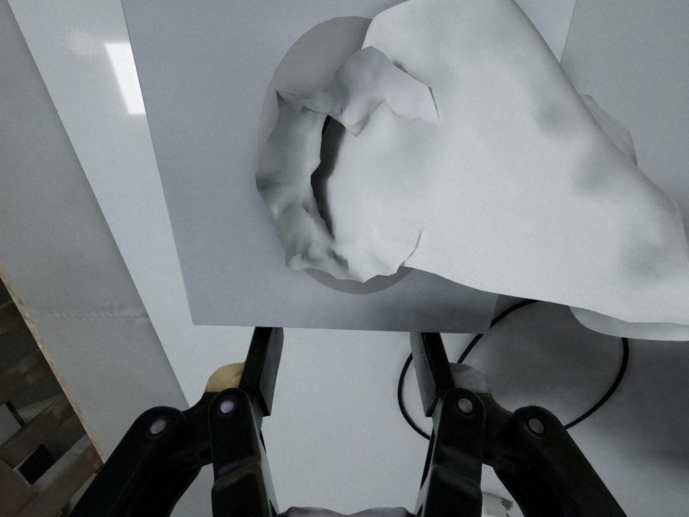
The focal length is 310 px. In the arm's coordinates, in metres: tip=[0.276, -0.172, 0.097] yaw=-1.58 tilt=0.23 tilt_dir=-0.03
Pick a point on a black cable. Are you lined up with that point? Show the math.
Black cable: at (622, 370)
Spot straight below the gripper: (344, 235)
Gap right in the picture ≈ 0.258 m
Gap up in the picture ≈ -0.132 m
Picture right, in the arm's axes = (cos(yaw), sin(yaw)) = (cos(-1.58), sin(-1.58)) = (-0.009, -1.000)
Picture up, in the arm's axes = (-sin(yaw), cos(yaw)) = (1.000, -0.009)
Move = gap right × picture right + gap up × picture up = 0.258 × (-0.009, -1.000) + (-0.132) × (1.000, -0.009) = (-0.134, -0.257) m
New position = tip + move = (0.276, -0.172) + (-0.134, -0.257) = (0.142, -0.429) m
Distance to move = √((-0.134)² + (-0.257)²) = 0.290 m
Lined up (within 0.02 m)? 0.290 ≥ 0.02, so no
